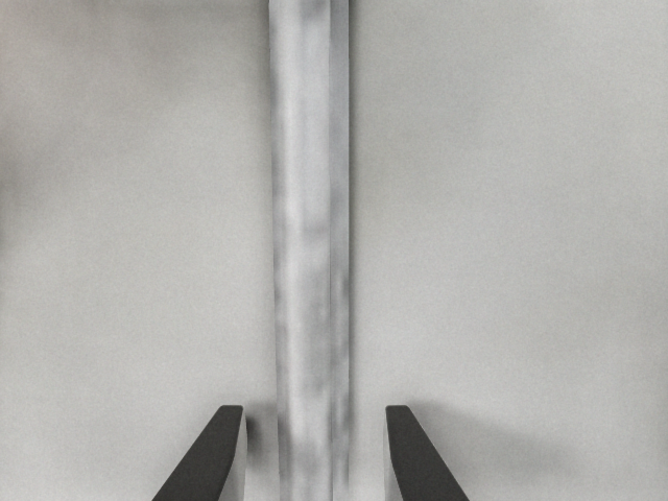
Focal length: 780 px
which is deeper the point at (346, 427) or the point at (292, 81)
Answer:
the point at (346, 427)
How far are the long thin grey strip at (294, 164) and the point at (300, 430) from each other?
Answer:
46 millimeters
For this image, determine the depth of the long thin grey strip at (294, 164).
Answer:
121 millimeters
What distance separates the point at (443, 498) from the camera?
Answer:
112 millimeters
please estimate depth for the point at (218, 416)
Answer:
130 millimeters
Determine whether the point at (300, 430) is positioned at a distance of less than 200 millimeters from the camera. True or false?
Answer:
true
